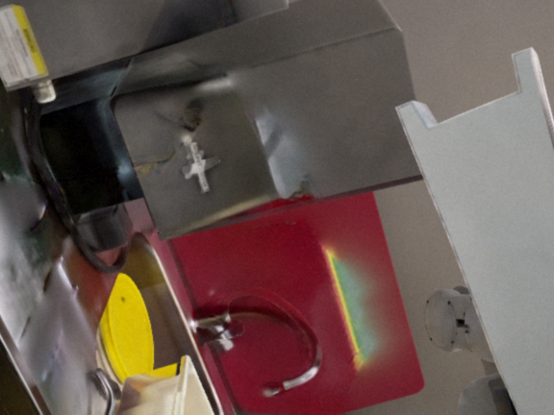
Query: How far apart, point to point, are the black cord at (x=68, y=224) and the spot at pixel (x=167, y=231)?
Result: ~15 centimeters
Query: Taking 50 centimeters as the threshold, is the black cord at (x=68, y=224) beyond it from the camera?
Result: yes
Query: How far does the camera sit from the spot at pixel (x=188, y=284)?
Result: ~151 centimeters
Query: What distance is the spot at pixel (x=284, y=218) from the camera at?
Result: ~147 centimeters
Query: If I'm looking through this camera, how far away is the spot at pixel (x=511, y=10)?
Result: ~136 centimeters
